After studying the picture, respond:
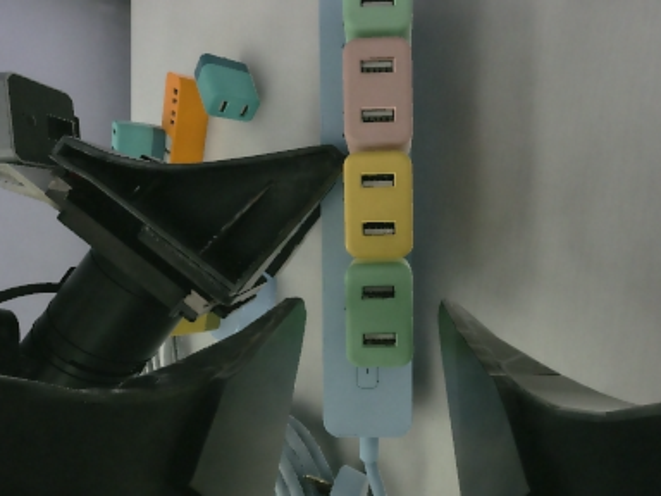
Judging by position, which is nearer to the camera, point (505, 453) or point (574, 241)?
point (505, 453)

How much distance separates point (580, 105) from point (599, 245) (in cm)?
5.4

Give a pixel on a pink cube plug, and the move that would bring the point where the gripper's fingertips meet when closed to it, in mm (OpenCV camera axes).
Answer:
(388, 92), offset (8, -74, 12)

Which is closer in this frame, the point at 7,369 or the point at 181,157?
the point at 7,369

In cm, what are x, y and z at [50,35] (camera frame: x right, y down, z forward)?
(-42.0, -32.2, 67.8)

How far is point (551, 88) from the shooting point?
16.0 cm

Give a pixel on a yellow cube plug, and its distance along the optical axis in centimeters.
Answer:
[374, 214], 15.6 centimeters

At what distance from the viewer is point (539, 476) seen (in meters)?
0.060

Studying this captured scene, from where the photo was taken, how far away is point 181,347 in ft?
1.727

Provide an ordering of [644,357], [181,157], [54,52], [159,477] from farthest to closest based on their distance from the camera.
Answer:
[54,52] → [181,157] → [644,357] → [159,477]

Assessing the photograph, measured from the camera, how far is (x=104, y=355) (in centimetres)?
21.3

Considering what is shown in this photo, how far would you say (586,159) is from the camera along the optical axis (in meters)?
0.150

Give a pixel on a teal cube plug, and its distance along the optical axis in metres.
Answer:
[219, 78], 0.341 metres

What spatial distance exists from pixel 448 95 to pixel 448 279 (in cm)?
9.1

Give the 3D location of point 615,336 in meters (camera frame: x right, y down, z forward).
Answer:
(0.105, 0.033, 0.144)

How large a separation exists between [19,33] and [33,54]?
0.029 m

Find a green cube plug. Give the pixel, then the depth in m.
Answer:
(379, 316), 0.157 m

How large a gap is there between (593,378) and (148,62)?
2.217 ft

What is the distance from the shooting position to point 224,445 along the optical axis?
0.080m

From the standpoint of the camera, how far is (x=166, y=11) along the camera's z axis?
558 millimetres

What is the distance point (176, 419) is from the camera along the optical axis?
2.70 inches
